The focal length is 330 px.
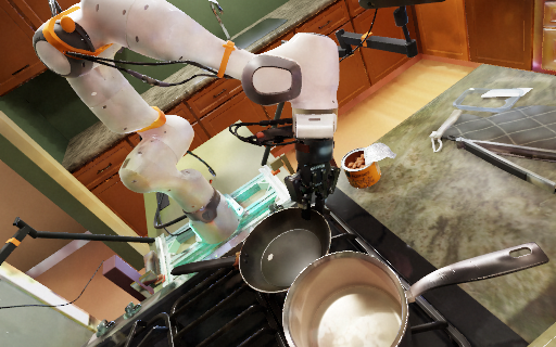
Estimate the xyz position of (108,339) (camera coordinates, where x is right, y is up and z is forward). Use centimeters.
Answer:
(-42.1, -41.3, 81.2)

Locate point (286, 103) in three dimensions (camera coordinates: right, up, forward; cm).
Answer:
(6.2, 53.3, 249.1)

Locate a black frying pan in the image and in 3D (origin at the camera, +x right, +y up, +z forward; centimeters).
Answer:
[294, 241], at (3.6, -14.6, 70.6)

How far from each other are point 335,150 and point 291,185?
1958mm

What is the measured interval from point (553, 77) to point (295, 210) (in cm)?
73.6

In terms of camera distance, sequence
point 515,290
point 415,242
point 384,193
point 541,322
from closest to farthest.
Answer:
point 541,322 < point 515,290 < point 415,242 < point 384,193

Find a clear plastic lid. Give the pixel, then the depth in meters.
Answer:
(514,93), 0.830 meters

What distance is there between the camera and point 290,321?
489 mm

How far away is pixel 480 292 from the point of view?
21.36 inches

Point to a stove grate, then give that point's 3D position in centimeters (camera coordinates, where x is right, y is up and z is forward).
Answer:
[444,324], at (25.0, -22.7, 49.1)

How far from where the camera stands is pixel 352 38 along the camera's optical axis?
78.2cm

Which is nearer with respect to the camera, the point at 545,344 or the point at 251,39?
the point at 545,344

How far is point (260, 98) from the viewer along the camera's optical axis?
589mm

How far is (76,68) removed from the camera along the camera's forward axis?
0.623 m

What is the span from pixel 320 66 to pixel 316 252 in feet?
1.170

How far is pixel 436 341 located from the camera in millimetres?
525

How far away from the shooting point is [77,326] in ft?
4.507

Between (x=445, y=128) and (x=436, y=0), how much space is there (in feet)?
1.196

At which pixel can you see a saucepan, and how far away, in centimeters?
[341, 316], 54.5 centimeters

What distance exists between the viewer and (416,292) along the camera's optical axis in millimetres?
442

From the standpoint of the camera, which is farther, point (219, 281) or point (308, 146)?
point (219, 281)
